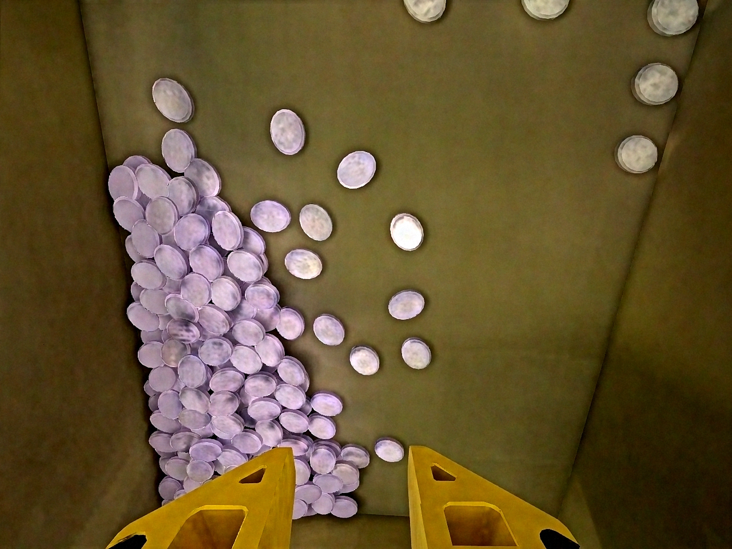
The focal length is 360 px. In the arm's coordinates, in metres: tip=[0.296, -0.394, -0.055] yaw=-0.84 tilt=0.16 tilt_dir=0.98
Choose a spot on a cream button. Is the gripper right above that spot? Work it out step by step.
Cream button: pixel (625, 151)
Where the gripper would land: (360, 363)
Gap right in the picture: about 0.077 m
Gap up in the picture: about 0.074 m
Picture right, in the arm's axes = (cos(yaw), sin(yaw)) = (cos(-0.84), sin(-0.84)) = (0.667, -0.745)
Picture up, in the arm's axes = (-sin(yaw), cos(yaw)) = (0.745, 0.667)
Move = gap right * picture right + gap up * picture up = 0.077 * (0.667, -0.745) + 0.074 * (0.745, 0.667) = (0.106, -0.008) m
New position = tip + move = (0.296, -0.394) + (0.106, -0.008) = (0.402, -0.402) m
Length of the move = sqrt(0.106^2 + (-0.008)^2) = 0.106 m
Lined up (within 0.02 m)? 0.106 >= 0.02, so no
